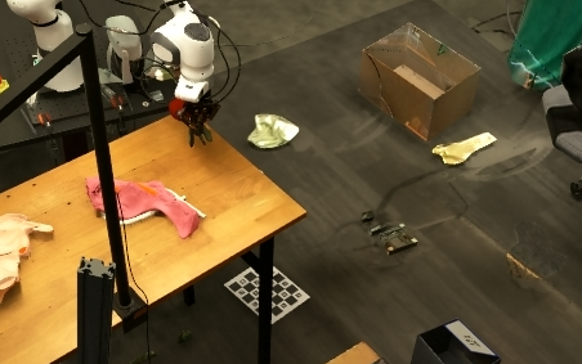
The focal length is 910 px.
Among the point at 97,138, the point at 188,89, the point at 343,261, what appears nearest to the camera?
the point at 97,138

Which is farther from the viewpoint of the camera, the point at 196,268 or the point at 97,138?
the point at 196,268

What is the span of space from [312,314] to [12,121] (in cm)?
132.6

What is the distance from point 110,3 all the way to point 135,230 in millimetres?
1122

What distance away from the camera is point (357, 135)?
4.231 meters

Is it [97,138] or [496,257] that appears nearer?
[97,138]

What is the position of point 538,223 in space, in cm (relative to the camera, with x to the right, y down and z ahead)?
(106.4, 17.7, 387.2)

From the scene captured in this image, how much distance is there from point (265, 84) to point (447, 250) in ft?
4.286

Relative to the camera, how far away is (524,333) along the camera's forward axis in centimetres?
344.7

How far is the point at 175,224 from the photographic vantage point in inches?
101.03

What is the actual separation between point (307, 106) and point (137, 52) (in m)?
1.630

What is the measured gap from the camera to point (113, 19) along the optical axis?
2.875 metres

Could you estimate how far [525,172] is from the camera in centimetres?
409.6

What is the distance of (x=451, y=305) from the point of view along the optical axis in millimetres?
3533

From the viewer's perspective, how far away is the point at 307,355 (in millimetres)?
3340

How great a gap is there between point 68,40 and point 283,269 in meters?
2.015

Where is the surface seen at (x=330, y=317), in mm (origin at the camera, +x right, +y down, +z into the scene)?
(150, 517, 3471)

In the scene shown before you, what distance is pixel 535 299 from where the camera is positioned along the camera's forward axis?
11.717ft

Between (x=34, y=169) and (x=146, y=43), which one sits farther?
(x=34, y=169)

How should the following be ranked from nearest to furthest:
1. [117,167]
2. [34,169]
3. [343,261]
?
[117,167] → [343,261] → [34,169]

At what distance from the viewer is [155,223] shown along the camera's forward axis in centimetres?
258.3

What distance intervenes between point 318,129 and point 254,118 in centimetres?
30.6

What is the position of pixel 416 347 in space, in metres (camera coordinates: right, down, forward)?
(0.446, 0.591, 3.215)
